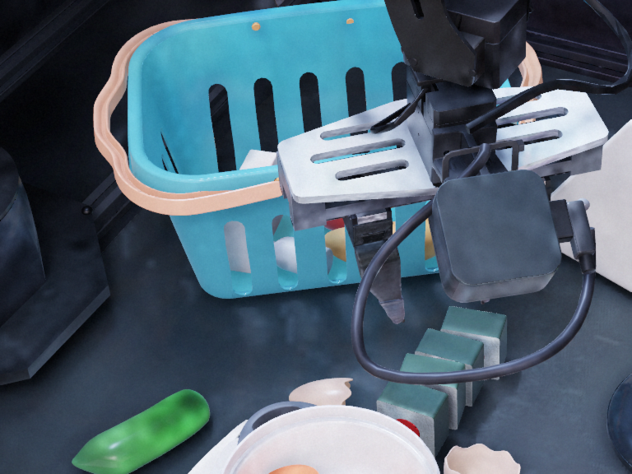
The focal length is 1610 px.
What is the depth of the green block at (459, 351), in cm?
96.6
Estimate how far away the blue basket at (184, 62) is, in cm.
111.3
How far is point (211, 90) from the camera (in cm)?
123.1
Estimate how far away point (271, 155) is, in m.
1.090
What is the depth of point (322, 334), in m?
1.040
